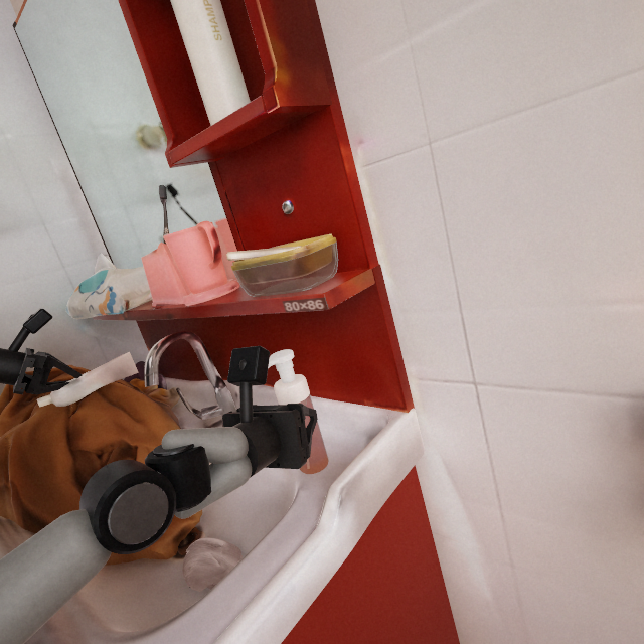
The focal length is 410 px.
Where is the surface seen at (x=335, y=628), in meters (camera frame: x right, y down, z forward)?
(0.017, 0.387, 0.524)

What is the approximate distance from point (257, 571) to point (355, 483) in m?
0.148

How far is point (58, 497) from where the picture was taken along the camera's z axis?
2.213 ft

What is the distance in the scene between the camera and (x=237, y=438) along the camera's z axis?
424 mm

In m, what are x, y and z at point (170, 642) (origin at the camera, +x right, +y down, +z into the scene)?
(-0.153, 0.324, 0.419)

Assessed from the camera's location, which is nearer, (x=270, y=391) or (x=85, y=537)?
(x=85, y=537)

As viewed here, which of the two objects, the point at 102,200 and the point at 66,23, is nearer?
the point at 66,23

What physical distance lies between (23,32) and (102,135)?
0.310 metres

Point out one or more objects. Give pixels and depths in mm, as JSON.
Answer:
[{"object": "white toothpaste tube", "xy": [76, 390], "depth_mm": 744}, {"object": "pink mug", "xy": [186, 247], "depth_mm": 652}, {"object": "chrome tap spout", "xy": [208, 368], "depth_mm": 797}, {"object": "white tissue pack", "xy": [120, 283], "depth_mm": 837}]

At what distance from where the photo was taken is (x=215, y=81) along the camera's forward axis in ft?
1.697

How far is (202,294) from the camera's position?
2.172ft

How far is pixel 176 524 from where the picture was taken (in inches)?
29.38

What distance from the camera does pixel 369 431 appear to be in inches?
24.96

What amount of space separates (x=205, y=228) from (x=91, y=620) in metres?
0.520

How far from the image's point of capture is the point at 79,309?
35.06 inches

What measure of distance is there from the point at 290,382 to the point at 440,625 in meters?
0.541

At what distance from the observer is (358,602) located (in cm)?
55.8

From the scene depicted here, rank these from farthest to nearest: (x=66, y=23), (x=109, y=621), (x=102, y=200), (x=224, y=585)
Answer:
1. (x=102, y=200)
2. (x=66, y=23)
3. (x=109, y=621)
4. (x=224, y=585)
